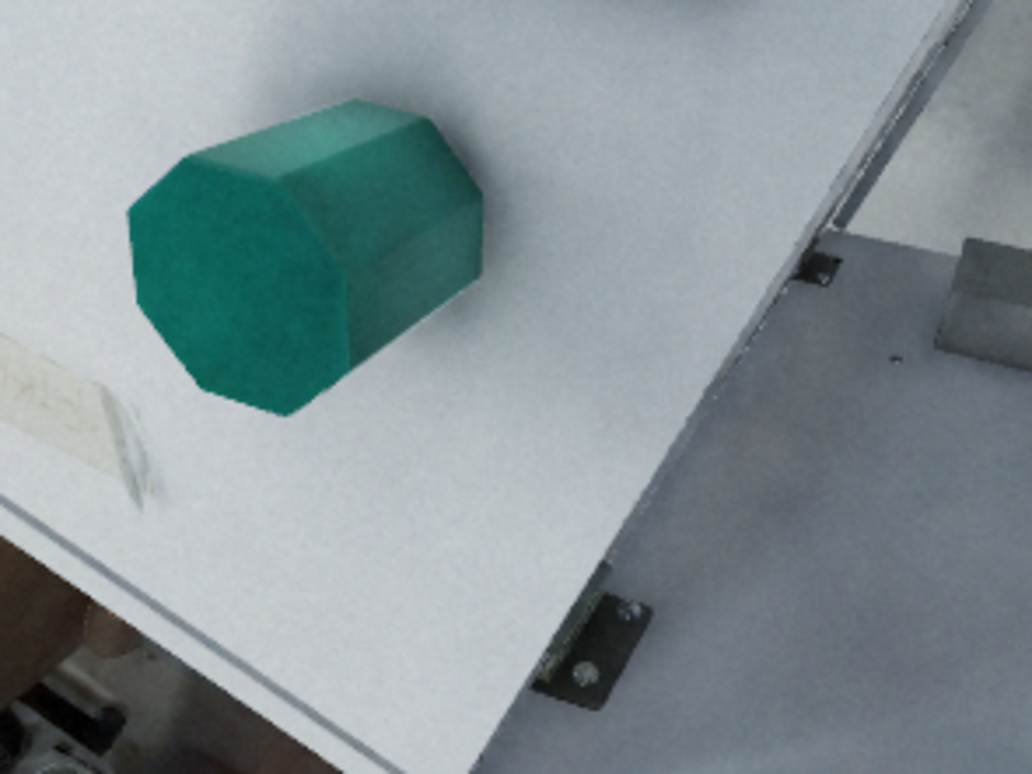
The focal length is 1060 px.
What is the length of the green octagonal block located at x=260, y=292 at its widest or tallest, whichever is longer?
close to 0.052m
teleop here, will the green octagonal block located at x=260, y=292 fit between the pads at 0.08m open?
yes
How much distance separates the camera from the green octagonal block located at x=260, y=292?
0.149m.
